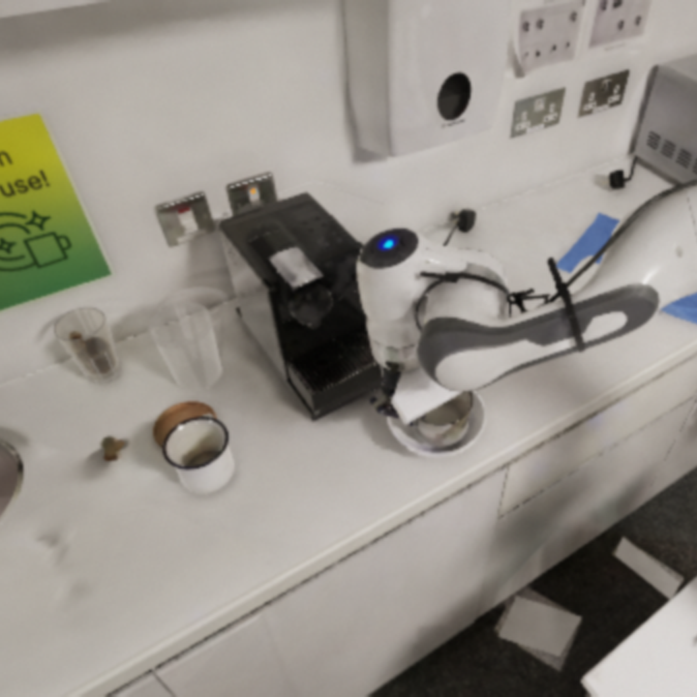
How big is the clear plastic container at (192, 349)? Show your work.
Real size ≈ 15.3 cm
Opposite edges: (176, 302), (192, 390)
Size in the image = √((192 - 176)² + (390 - 302)²) = 89 px
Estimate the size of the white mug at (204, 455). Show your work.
Real size ≈ 11.5 cm
Opposite edges: (180, 422), (225, 483)
Size in the image = √((225 - 180)² + (483 - 422)²) = 76 px
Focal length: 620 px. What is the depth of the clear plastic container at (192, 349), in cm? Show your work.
Depth = focal length × real size / size in the image = 620 × 15.3 / 89 = 106.6 cm
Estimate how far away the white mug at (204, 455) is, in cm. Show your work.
Depth = focal length × real size / size in the image = 620 × 11.5 / 76 = 93.8 cm
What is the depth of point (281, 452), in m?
1.002
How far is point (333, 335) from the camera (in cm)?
106.5
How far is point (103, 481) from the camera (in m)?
0.956
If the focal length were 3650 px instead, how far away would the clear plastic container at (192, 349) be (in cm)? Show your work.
Depth = focal length × real size / size in the image = 3650 × 15.3 / 89 = 627.5 cm
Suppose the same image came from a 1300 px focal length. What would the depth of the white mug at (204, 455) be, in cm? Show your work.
Depth = focal length × real size / size in the image = 1300 × 11.5 / 76 = 196.7 cm
